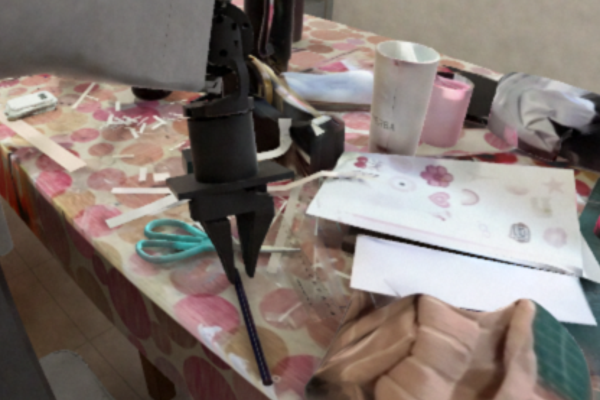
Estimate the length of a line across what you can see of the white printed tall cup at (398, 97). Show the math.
True size ≈ 7.5 cm
Edges: (372, 96), (429, 100)
Size in the image = √((429 - 372)² + (100 - 96)²) = 57 px
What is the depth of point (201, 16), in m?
0.36
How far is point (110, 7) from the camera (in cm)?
28.1
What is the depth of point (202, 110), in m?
0.41
